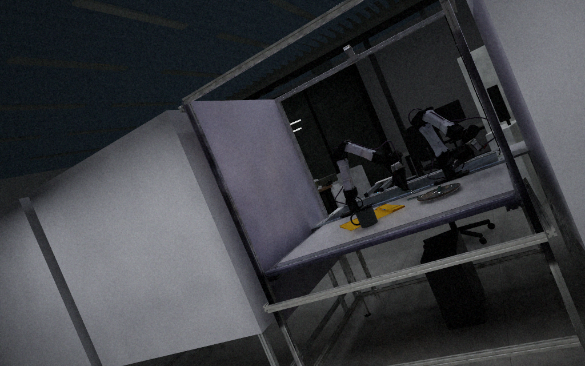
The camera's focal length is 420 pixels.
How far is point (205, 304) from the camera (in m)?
2.244
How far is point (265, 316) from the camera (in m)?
2.206
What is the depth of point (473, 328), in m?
2.256
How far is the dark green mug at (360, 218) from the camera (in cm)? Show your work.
True size ~ 12.3 cm
Edge pixels: (351, 223), (375, 213)
Size in pixels = sqrt((375 - 351)**2 + (223 - 213)**2) = 26 px
Distance from the camera = focal length * true size / size in pixels = 420 * 12.3 / 26 = 198.7 cm
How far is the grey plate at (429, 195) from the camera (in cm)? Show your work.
True size ~ 21.2 cm
Edge pixels: (417, 200), (460, 185)
Size in pixels = sqrt((460 - 417)**2 + (200 - 185)**2) = 46 px
Distance from the camera = focal length * true size / size in pixels = 420 * 21.2 / 46 = 193.6 cm
